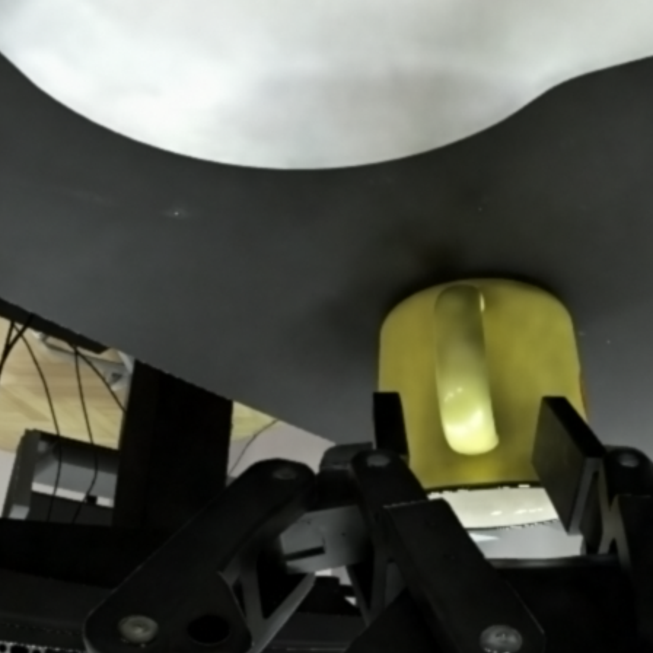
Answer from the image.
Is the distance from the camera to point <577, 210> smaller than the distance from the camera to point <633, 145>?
no

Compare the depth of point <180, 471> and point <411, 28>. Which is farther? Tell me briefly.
Point <180, 471>, by depth.

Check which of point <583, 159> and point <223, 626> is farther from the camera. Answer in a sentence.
Point <583, 159> lies farther out.

